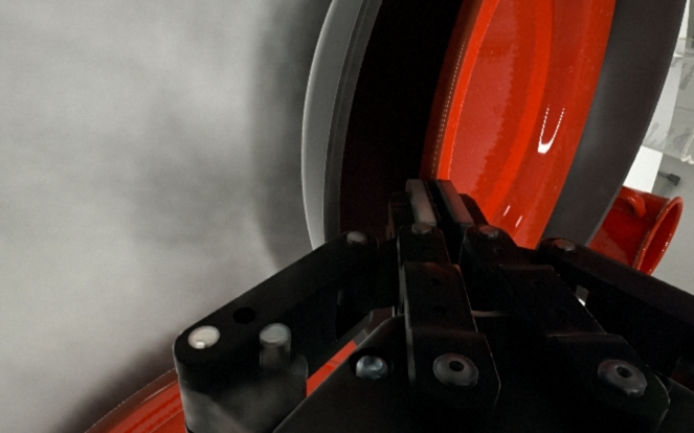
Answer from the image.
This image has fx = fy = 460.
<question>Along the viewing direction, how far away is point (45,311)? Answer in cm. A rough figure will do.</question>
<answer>16 centimetres from the camera.</answer>
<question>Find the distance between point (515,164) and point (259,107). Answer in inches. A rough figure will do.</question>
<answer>Around 8 inches, point to point.</answer>
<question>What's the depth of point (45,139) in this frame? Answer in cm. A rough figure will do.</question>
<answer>Point (45,139) sits about 14 centimetres away.</answer>
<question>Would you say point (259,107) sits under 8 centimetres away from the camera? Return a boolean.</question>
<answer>False</answer>
